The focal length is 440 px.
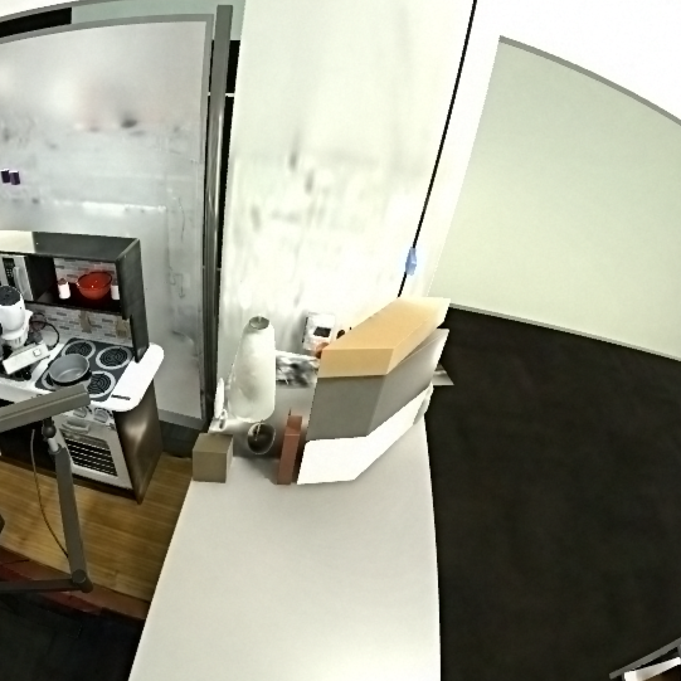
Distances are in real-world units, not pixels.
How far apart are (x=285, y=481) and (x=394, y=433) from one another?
0.242 m

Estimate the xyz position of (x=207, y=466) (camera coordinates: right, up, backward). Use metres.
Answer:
(-0.229, -0.218, -0.711)

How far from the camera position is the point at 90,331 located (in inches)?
49.77

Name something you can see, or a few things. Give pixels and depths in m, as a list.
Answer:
- open carton [393, 334]: 0.666 m
- open box [353, 400]: 0.682 m

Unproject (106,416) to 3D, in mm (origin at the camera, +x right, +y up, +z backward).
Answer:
(-660, -210, -1102)

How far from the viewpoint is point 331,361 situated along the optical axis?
24.44 inches

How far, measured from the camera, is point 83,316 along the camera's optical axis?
4.011 feet

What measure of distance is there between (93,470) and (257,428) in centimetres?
91.3

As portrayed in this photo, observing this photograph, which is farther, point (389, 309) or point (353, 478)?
point (353, 478)

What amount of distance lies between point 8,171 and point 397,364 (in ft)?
4.981

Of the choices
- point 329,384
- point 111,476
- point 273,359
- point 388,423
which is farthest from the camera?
point 111,476

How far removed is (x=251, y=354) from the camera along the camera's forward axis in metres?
0.805

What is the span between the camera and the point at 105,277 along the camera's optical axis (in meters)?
1.142

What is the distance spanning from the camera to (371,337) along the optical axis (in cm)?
64.8

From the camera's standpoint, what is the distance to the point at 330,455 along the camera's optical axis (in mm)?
735

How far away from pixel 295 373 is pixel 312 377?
4.2 centimetres

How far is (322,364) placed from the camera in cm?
61.9

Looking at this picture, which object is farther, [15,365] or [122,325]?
[122,325]
